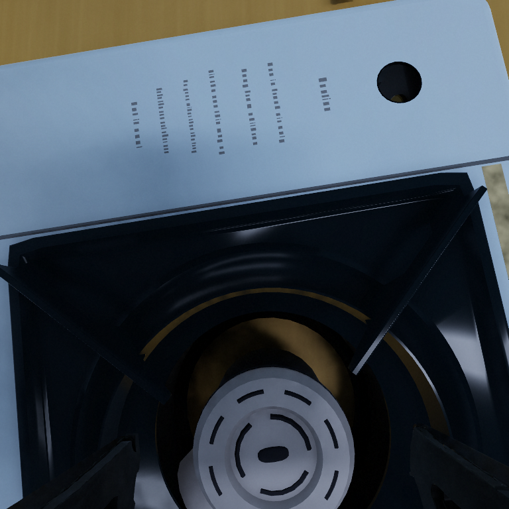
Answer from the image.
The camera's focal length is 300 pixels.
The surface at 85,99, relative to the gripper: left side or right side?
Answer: left
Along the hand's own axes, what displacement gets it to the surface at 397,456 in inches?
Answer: right: 2.4, then down: 2.0, then forward: 1.9
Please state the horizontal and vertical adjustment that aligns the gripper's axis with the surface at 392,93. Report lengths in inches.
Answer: right: 3.0, then up: 5.2
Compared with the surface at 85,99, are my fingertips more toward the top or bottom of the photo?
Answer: bottom
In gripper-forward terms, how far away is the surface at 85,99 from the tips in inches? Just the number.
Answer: 3.4
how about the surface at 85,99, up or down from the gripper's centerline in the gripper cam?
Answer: up
